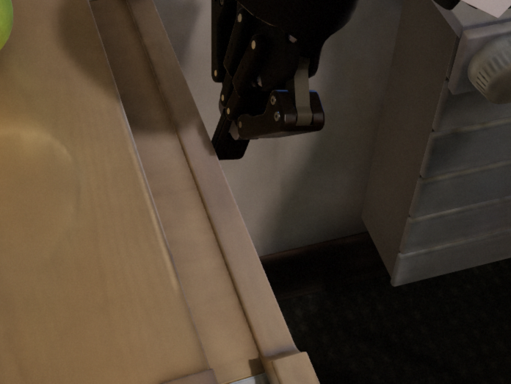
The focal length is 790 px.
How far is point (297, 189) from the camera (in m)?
1.057
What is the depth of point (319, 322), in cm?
121.9
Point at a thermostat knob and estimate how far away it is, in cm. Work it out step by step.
Location: (496, 72)
Opposite edges: (498, 36), (498, 104)
Size in the image = 104 - 36 = 68 px
Real size ≈ 6.4 cm
Distance = focal length × real size / size in the image = 790 × 6.4 / 68 = 74.4 cm
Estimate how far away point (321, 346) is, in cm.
119.2
